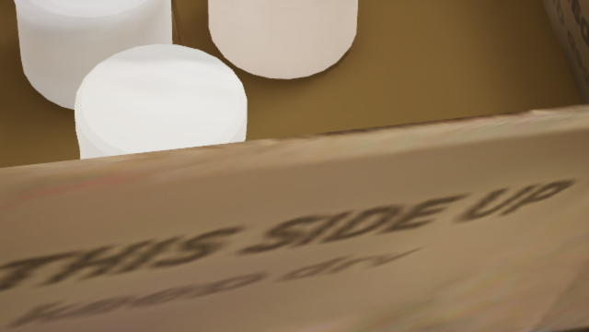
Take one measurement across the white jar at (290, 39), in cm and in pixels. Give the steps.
Real span ≈ 6.8 cm
Opposite edges: (211, 39), (354, 39)
Apparent span = 354 - 211 = 143 px
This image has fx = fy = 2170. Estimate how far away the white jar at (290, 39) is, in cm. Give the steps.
Distance from the camera = focal length * real span / apparent span = 2170 * 6.8 / 143 = 103.2 cm
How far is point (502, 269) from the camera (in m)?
0.908
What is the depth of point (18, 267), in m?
0.855
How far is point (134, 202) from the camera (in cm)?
83.9
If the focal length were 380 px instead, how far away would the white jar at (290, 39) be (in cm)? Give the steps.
Distance from the camera = focal length * real span / apparent span = 380 * 6.8 / 143 = 18.1 cm
